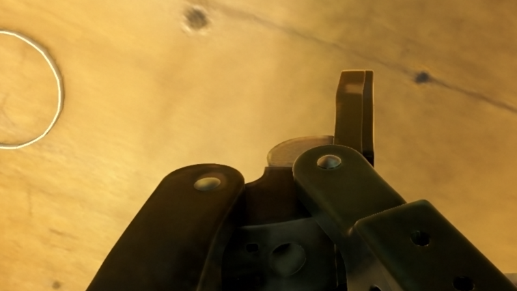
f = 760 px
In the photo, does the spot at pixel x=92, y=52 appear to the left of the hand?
Yes.
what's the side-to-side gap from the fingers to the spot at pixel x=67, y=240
Left by 15.4 centimeters.
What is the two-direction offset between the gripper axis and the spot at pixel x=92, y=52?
Left by 13.7 centimeters, down by 3.8 centimeters.
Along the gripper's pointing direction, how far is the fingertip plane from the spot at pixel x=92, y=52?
12.1 centimeters.
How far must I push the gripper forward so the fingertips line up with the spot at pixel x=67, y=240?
10.9 centimeters.
